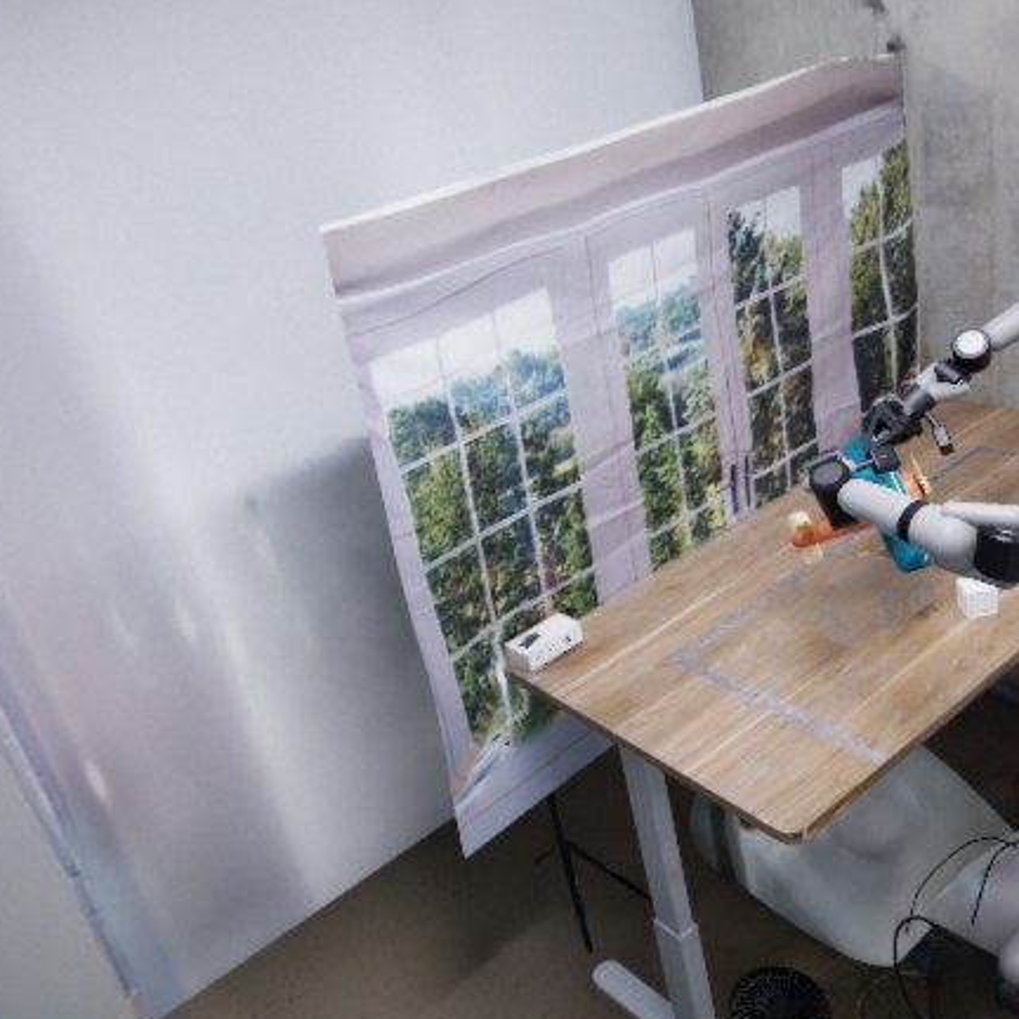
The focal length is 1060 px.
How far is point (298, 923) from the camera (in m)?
2.835
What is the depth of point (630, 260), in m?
2.048
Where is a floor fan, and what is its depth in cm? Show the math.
Location: (793, 1003)
Endpoints: (728, 1017), (832, 1017)
Span in pixels = 832 − 728 = 104 px
True span ≈ 20.9 cm
Depth = focal length × true span ÷ span in pixels = 1060 × 20.9 ÷ 104 = 213.0 cm
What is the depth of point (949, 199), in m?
2.555
